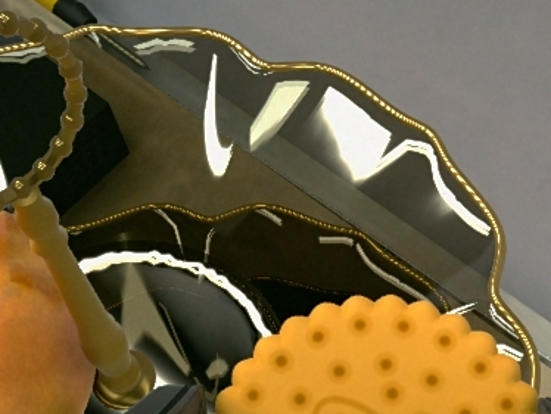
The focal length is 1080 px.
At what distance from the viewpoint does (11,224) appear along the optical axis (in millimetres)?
231

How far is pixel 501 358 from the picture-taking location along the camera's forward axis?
0.143 metres

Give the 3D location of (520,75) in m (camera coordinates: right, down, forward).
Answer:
(0.088, -0.047, 0.388)

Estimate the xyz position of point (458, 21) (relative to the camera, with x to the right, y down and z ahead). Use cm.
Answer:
(6.6, -6.7, 39.1)

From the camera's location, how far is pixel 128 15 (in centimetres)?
59.8

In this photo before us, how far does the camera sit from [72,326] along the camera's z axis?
22.3 centimetres

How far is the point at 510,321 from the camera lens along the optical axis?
0.725ft

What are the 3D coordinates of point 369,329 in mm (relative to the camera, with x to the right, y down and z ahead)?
(13, 17, 146)

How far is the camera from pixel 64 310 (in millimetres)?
222

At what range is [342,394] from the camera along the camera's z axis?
144 millimetres

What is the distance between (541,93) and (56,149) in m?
0.259

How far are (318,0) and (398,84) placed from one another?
0.156 feet

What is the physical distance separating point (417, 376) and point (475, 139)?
1.006 ft

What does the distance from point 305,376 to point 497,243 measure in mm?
98

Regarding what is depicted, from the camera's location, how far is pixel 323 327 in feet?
0.482

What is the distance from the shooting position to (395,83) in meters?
0.452
